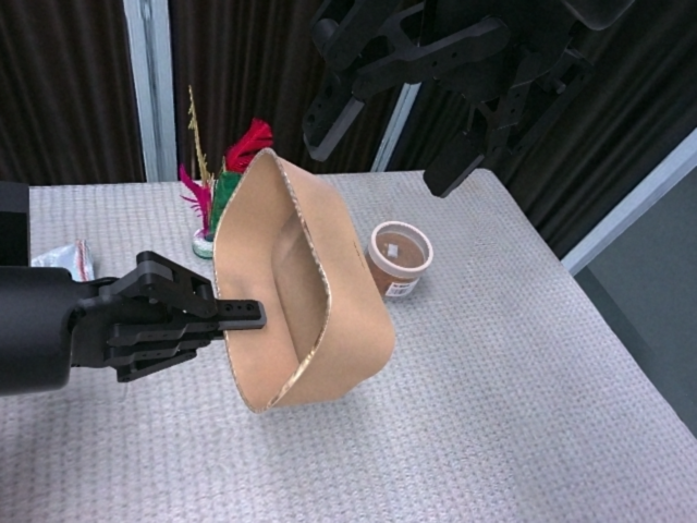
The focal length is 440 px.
**How do the light brown box at <264, 248> and the colourful feather shuttlecock at <210, 224> compare, which is closer to the camera? Answer in a sentence.**
The light brown box is nearer the lens.

**I'd like the distance from the camera to the point at <533, 107>. In centimetres, please. Tell me briefly.**
Maybe 24.7 cm.

**What's the distance to the point at <183, 352> from the camera position (centimetres)? Tell me briefly.**
Approximately 32.4 cm.

**How much distance separates the camera from the point at <99, 311> (centimetres)? Tell me briefly.**
Roughly 25.3 cm from the viewpoint.

**Which is the more faraway one, the point at <24, 243> or the point at <49, 367>? Answer in a sentence.**
The point at <24, 243> is the more distant one.

